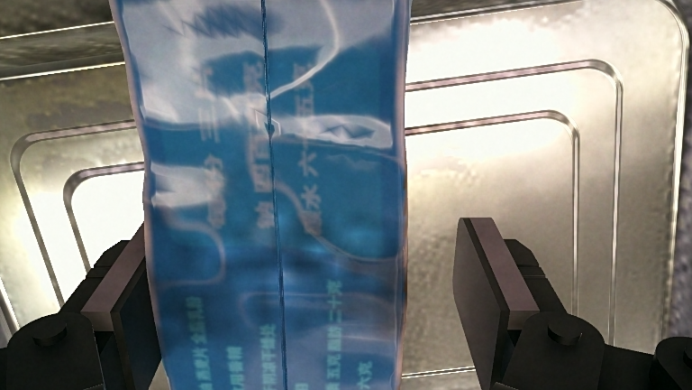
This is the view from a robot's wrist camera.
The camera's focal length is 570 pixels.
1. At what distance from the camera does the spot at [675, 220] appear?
0.170 m
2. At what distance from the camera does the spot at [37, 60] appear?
0.148 m
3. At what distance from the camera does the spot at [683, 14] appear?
0.150 m
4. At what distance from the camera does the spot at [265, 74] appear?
0.091 m
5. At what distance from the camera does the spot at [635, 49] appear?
0.153 m
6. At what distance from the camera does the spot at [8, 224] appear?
0.170 m
